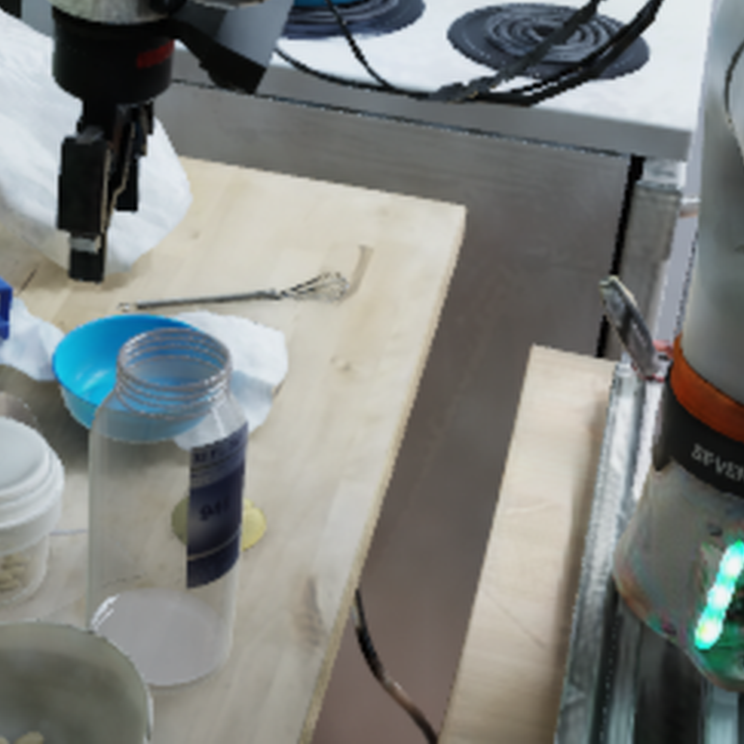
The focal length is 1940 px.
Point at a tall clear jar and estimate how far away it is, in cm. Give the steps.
Position in the image: (191, 460)
Opposite edges: (160, 694), (172, 328)
Apparent span = sqrt((172 - 160)^2 + (694 - 328)^2) = 366 px
Real span ≈ 20.1 cm
Distance = focal length * real span / apparent span = 1940 * 20.1 / 366 = 106.5 cm
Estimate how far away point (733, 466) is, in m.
1.073
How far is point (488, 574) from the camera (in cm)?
124.3
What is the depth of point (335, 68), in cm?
179.6
